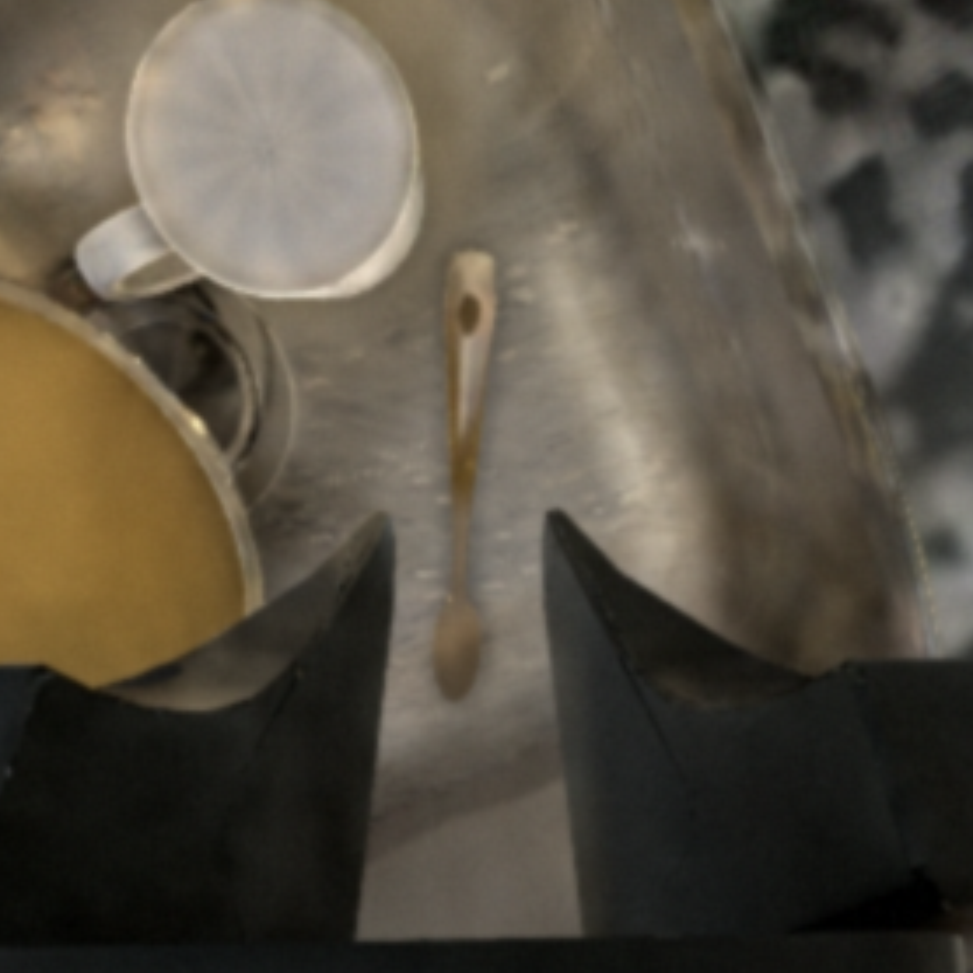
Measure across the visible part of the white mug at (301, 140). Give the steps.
Real size ≈ 8.2 cm
Edges: (126, 144), (416, 139)
Size in the image = √((416 − 126)² + (144 − 139)²) = 290 px
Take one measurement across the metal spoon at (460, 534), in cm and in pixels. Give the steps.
Real size ≈ 18.8 cm
Edges: (454, 702), (471, 252)
Size in the image = √((471 − 454)² + (702 − 252)²) = 450 px
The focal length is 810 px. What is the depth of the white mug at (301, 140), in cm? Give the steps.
Depth = focal length × real size / size in the image = 810 × 8.2 / 290 = 22.9 cm
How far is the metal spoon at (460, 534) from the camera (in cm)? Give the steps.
Depth = focal length × real size / size in the image = 810 × 18.8 / 450 = 33.8 cm
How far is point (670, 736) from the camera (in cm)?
6.7
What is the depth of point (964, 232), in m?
0.153
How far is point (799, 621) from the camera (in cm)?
25.8
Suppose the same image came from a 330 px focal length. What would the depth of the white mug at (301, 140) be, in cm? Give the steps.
Depth = focal length × real size / size in the image = 330 × 8.2 / 290 = 9.3 cm
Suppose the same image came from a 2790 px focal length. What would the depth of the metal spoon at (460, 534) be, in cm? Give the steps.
Depth = focal length × real size / size in the image = 2790 × 18.8 / 450 = 116.6 cm
